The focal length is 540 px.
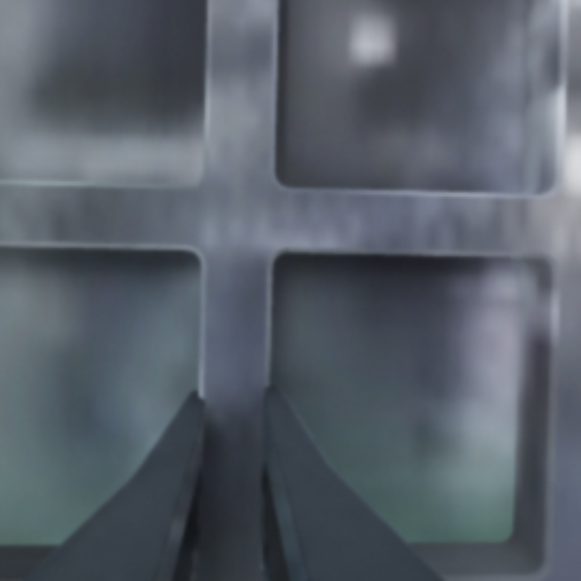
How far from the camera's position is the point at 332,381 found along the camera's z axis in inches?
4.84

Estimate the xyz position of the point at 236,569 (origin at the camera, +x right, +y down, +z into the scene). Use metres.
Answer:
(-0.011, 0.055, 0.110)

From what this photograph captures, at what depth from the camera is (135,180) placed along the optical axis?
115 millimetres

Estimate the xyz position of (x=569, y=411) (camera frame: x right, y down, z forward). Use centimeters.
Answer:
(5.6, 2.4, 11.4)

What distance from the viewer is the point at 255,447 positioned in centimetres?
10.9

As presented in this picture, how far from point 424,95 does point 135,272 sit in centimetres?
7.6

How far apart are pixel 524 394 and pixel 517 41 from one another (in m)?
0.080

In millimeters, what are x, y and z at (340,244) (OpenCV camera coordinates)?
(10, -10, 107)

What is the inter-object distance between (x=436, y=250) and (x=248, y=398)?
4.8cm

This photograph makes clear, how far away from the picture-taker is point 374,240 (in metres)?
0.107

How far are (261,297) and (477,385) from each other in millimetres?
56

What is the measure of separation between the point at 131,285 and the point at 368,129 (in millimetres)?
63

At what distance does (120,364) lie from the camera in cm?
11.8

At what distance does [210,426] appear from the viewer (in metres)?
0.107

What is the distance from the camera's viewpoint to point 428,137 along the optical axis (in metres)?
0.120

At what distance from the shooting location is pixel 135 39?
11.2 centimetres

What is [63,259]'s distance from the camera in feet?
0.377

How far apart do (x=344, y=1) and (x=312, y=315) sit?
0.231ft
